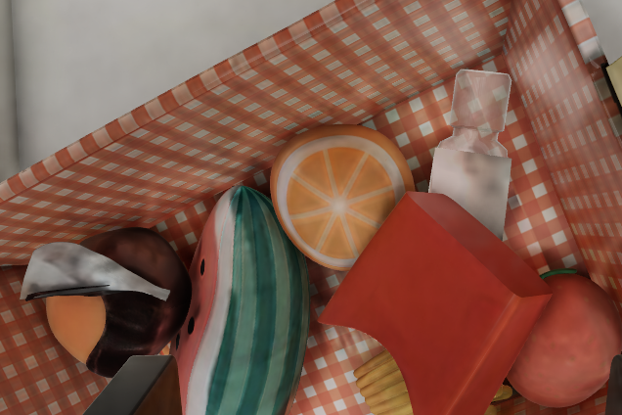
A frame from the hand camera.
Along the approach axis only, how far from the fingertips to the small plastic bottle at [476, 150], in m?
0.18
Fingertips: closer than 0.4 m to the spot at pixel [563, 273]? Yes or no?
Yes
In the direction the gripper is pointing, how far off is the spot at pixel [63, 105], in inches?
10
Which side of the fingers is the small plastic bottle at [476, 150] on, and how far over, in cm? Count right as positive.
4
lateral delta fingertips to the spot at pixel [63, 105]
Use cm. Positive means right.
-15
